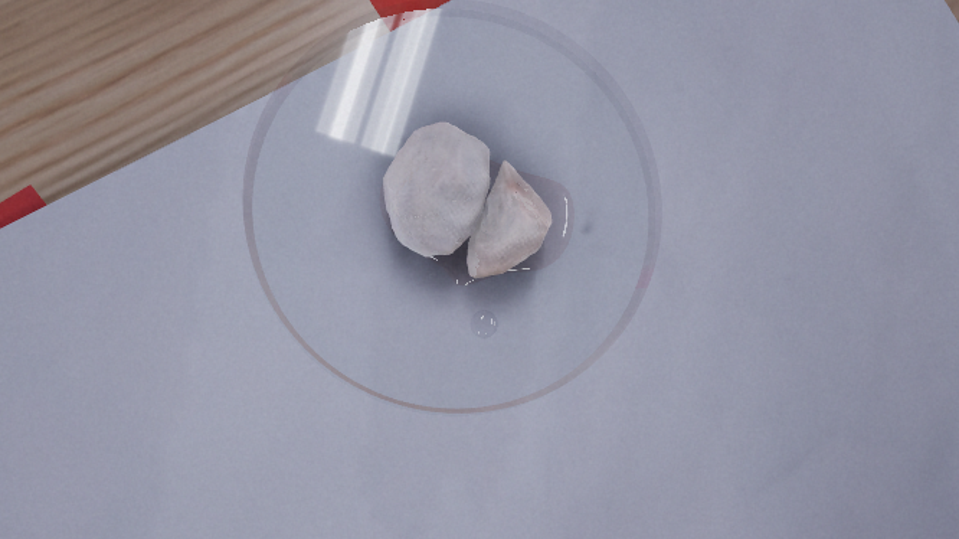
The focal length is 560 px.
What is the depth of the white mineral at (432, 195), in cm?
11.4
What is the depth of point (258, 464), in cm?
11.8
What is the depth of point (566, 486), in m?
0.129
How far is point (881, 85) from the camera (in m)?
0.151
